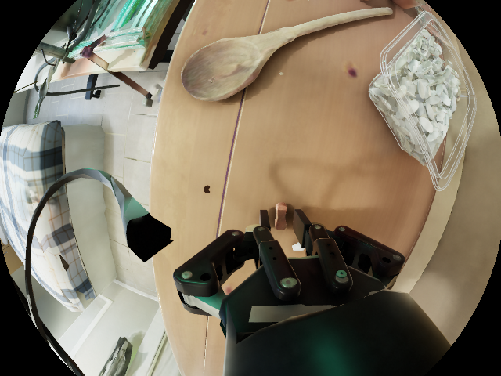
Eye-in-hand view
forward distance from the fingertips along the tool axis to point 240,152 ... 10 mm.
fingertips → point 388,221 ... 154 mm.
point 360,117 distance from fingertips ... 135 mm.
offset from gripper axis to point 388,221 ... 153 mm to the right, then 17 mm down.
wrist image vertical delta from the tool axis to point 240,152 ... 62 mm up.
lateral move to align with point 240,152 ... 37 mm to the left.
